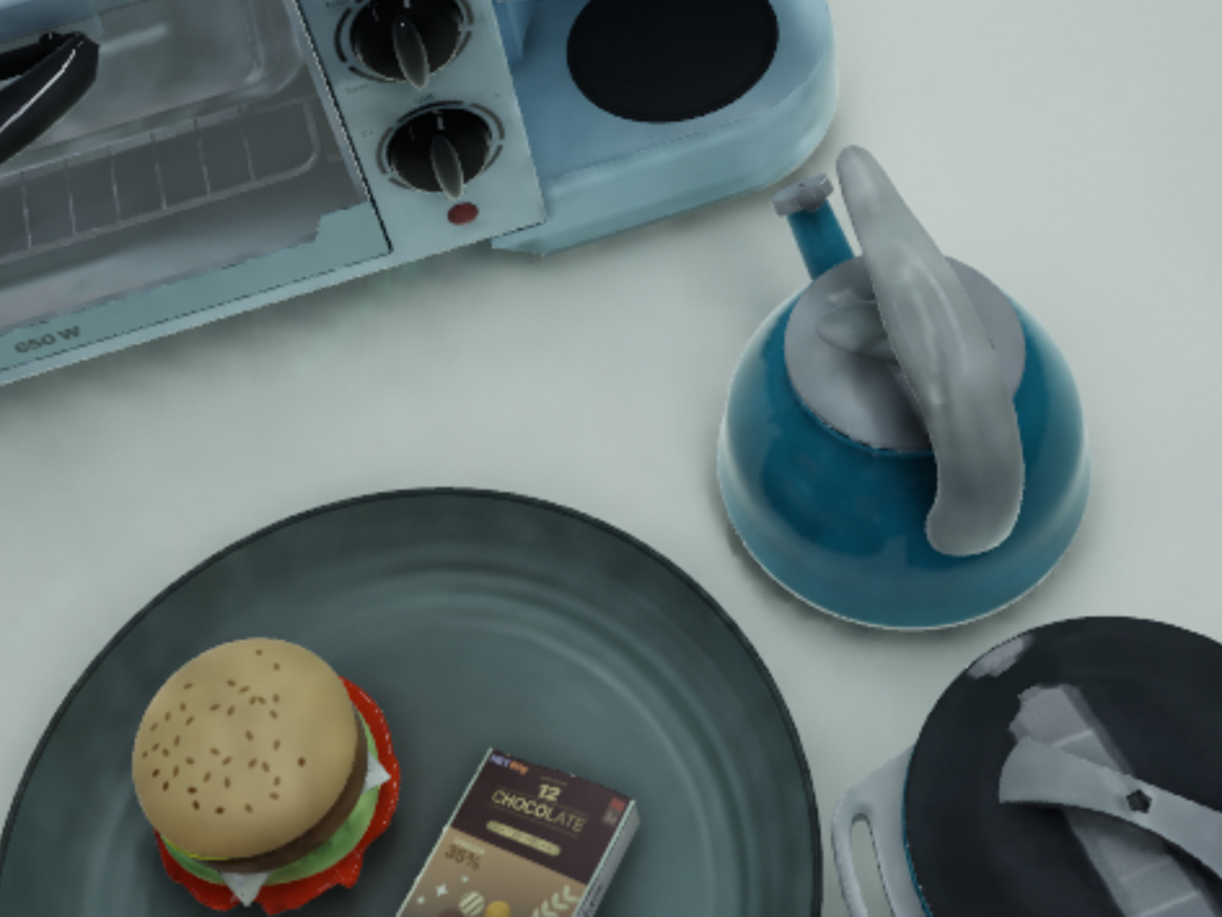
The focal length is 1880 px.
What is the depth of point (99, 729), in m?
0.60
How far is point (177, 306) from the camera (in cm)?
66.8
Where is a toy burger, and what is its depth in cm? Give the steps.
Pixel: (301, 752)
Opposite edges: (218, 645), (314, 898)
Size in the image = √((314 - 218)² + (898 - 645)²) = 271 px
Actual size ≈ 8.0 cm
Depth = focal length × actual size / size in the image = 1880 × 8.0 / 271 = 55.5 cm
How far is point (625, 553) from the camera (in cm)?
60.1
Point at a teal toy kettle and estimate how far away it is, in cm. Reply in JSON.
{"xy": [780, 462], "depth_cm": 58.4}
